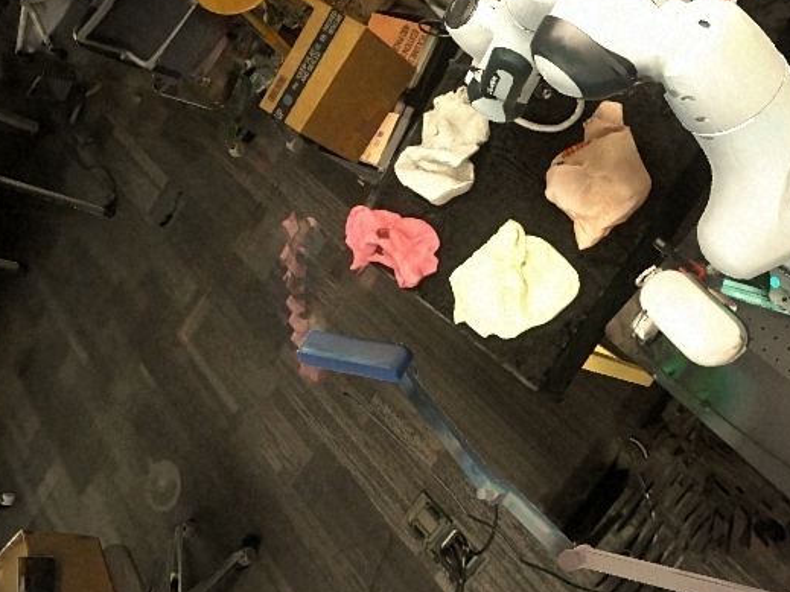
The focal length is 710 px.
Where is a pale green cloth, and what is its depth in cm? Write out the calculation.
Pixel: (503, 294)
Endpoints: (470, 326), (553, 248)
Apparent span = √((553 − 470)² + (326 − 248)²) = 114 px
Real span ≈ 22.6 cm
Distance = focal length × real span ÷ apparent span = 710 × 22.6 ÷ 114 = 140.8 cm
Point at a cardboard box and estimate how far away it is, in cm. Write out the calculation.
Pixel: (349, 79)
Endpoints: (309, 136), (370, 30)
Apparent span = √((370 − 309)² + (136 − 30)²) = 122 px
Real span ≈ 32.8 cm
Distance = focal length × real span ÷ apparent span = 710 × 32.8 ÷ 122 = 190.9 cm
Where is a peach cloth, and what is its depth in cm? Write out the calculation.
Pixel: (615, 190)
Endpoints: (557, 205), (634, 144)
Apparent span = √((634 − 557)² + (205 − 144)²) = 98 px
Real span ≈ 17.7 cm
Distance = focal length × real span ÷ apparent span = 710 × 17.7 ÷ 98 = 128.2 cm
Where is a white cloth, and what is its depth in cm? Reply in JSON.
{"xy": [439, 165], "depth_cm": 149.8}
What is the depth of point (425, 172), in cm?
152.3
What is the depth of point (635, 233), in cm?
131.0
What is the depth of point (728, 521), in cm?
192.2
